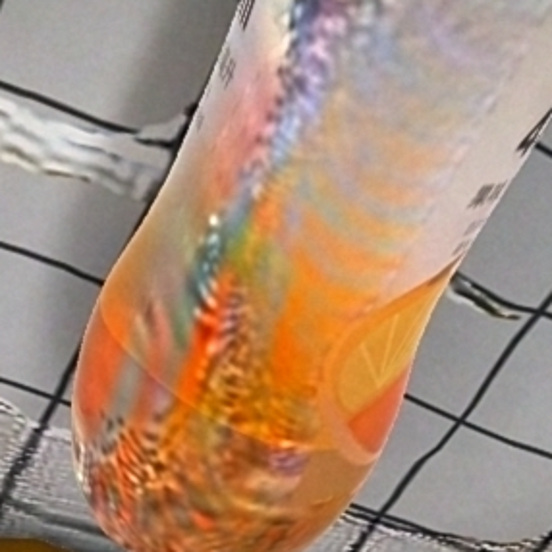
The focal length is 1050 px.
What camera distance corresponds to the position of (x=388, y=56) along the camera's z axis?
0.495 ft

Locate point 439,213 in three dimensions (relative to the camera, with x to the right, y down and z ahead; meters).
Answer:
(0.026, -0.010, 0.169)

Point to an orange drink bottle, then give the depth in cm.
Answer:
[373,47], 15.1 cm

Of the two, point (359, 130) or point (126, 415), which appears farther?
point (126, 415)

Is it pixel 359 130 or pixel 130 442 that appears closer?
pixel 359 130

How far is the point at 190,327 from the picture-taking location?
187 millimetres

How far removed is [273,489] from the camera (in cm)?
19.5

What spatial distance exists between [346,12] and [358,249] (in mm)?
39

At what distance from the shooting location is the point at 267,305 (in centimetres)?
17.9

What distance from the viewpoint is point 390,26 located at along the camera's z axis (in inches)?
5.85

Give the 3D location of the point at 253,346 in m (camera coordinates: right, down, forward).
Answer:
(-0.004, 0.012, 0.183)

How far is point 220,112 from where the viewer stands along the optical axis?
17.6 cm

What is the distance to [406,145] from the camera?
15.9 cm

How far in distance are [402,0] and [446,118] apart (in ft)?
0.063

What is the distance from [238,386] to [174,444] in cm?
1.8

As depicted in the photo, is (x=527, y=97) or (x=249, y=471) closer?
(x=527, y=97)

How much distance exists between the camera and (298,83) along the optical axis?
159mm

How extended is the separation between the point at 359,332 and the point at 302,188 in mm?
30
